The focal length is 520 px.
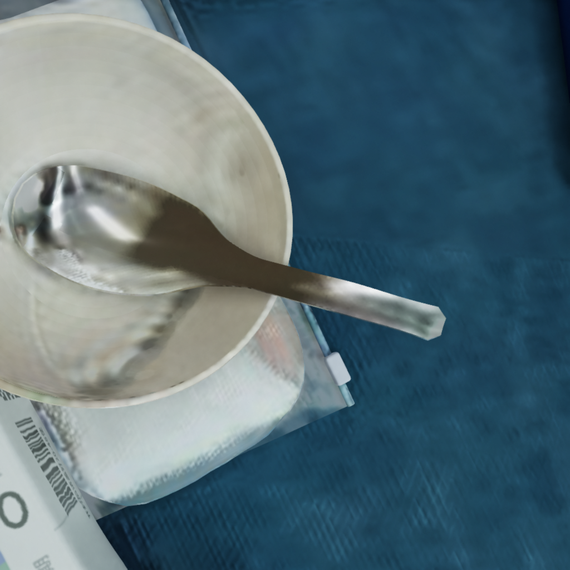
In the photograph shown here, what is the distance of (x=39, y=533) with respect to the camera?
0.16 m

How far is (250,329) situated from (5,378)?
72mm

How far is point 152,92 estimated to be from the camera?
186 millimetres

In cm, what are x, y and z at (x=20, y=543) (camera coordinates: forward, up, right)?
(15.7, -7.8, -8.0)

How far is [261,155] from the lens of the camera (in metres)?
0.18

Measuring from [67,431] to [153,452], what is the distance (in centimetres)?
3.4

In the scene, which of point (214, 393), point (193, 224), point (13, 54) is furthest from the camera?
point (214, 393)

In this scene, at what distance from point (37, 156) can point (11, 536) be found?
127mm

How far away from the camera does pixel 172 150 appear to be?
0.20 m

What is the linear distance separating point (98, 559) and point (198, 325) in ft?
0.28

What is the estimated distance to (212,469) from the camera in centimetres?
21.2

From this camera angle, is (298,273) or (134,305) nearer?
(298,273)

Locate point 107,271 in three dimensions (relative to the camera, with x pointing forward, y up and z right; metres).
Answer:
(0.191, 0.005, -0.065)

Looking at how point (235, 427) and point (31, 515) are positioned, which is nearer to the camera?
point (31, 515)

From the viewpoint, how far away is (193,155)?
202 mm

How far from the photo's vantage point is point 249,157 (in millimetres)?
188

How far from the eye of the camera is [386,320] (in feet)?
0.52
